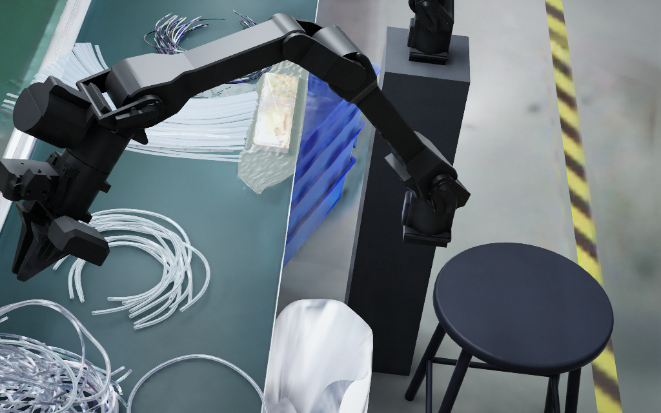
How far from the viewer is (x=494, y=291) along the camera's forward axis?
7.321ft

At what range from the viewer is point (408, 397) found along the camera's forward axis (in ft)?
8.415

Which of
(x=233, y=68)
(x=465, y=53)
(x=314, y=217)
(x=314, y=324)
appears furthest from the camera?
(x=314, y=217)

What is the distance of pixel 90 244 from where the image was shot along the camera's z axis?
1449 millimetres

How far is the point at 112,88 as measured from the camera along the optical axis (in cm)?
148.0

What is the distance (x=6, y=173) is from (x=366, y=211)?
100.3 cm

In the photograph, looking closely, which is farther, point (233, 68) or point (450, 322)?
point (450, 322)

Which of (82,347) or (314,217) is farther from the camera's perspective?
(314,217)

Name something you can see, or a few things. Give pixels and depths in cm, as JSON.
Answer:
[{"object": "flat rectangular block", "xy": [261, 149], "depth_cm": 197.6}]

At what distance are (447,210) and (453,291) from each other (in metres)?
0.442

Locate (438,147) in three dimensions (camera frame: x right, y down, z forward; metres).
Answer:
(0.182, -0.100, 2.271)

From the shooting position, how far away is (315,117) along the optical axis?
2779mm

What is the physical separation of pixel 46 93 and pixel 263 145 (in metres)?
0.585

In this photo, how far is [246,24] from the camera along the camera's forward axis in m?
2.206

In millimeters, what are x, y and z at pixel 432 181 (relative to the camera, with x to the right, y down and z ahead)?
(134, -33, 1764)

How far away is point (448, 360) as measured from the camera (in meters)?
2.480

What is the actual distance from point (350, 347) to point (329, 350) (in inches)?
1.53

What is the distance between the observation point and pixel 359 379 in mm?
1797
